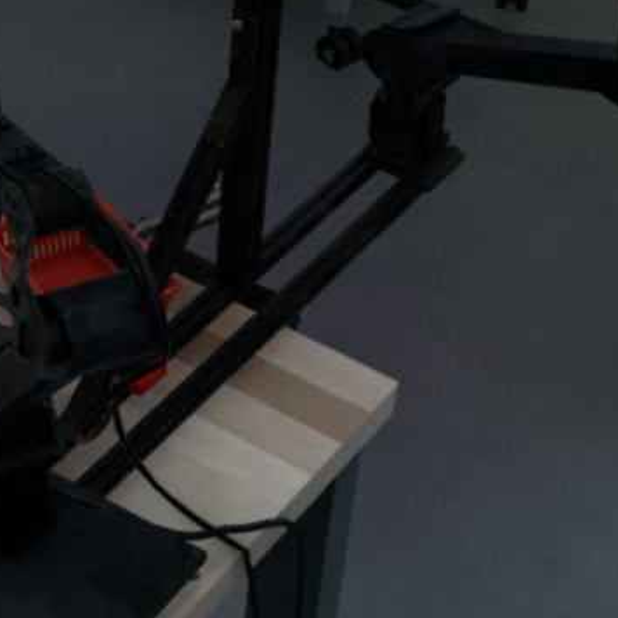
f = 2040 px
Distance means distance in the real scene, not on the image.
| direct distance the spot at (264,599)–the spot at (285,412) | 0.26 metres. |
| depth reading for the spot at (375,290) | 3.13 metres. |
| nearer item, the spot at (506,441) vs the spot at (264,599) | The spot at (264,599). |
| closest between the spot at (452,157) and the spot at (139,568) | The spot at (139,568). |
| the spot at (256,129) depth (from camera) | 1.70 metres. |
